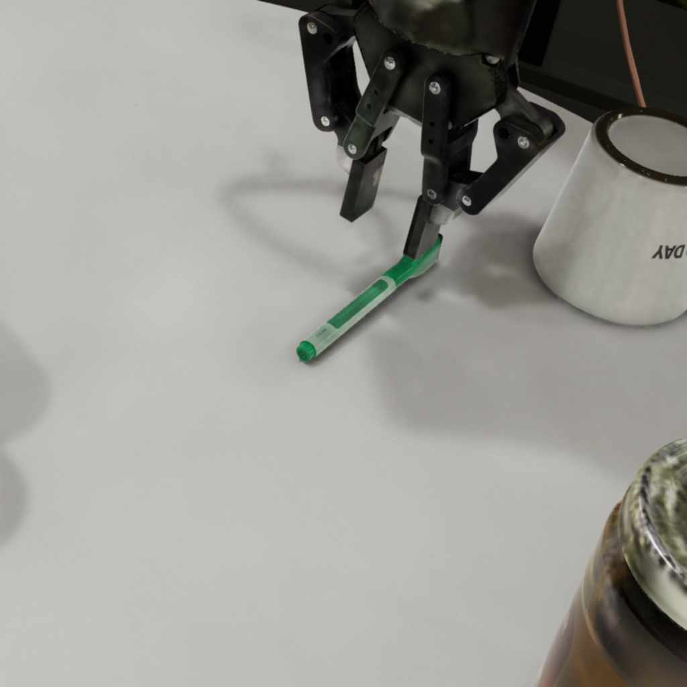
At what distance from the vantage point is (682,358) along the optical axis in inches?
29.29

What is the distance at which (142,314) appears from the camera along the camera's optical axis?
69.2 centimetres

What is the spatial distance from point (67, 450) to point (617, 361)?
29.6 centimetres

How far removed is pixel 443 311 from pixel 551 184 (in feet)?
0.520

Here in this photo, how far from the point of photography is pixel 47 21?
0.889 meters

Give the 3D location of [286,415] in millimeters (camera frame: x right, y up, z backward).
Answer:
(-27, -34, -657)

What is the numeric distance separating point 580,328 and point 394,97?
17.8cm

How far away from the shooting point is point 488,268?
0.773 meters

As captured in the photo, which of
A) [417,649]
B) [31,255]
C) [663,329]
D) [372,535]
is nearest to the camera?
[417,649]

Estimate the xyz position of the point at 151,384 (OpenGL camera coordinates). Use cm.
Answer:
(-9.2, -1.9, -65.6)

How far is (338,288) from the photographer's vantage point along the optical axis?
73.6 centimetres

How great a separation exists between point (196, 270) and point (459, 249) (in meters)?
0.155

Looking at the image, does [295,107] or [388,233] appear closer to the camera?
[388,233]

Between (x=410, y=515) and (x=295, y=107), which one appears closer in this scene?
(x=410, y=515)

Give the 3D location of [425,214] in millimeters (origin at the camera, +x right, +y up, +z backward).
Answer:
(40, 63, -675)

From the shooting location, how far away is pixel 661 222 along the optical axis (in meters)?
0.718

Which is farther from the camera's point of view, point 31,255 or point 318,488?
point 31,255

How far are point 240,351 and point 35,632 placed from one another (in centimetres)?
19.4

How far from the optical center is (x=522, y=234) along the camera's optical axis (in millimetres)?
805

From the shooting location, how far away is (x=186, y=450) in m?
0.628

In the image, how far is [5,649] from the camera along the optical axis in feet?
1.748

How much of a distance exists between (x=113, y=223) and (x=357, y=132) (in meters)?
0.154

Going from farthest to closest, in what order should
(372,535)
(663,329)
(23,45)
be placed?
1. (23,45)
2. (663,329)
3. (372,535)
